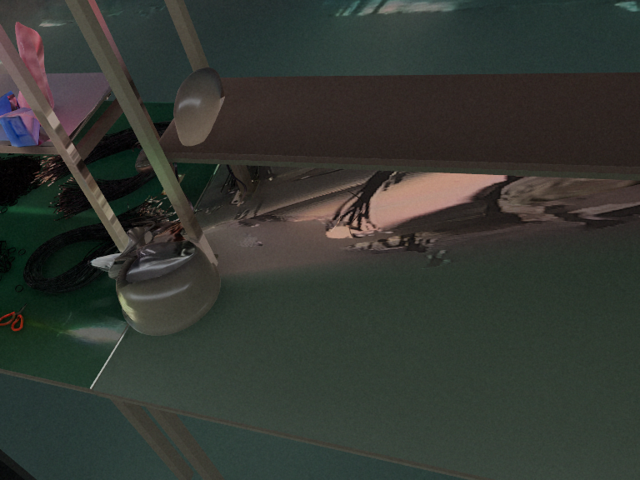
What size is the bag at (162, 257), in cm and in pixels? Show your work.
True size ≈ 18.4 cm
Edge pixels: (130, 266), (197, 249)
Size in pixels = √((197 − 130)² + (266 − 249)²) = 69 px
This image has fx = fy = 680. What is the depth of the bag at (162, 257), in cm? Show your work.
Distance from the camera = focal length × true size / size in pixels = 680 × 18.4 / 69 = 181.3 cm
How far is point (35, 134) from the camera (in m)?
1.81
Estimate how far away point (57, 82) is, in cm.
204.7
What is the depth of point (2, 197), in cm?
244.9
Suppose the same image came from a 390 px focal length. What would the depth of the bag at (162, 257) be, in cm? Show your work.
Distance from the camera = focal length × true size / size in pixels = 390 × 18.4 / 69 = 104.0 cm
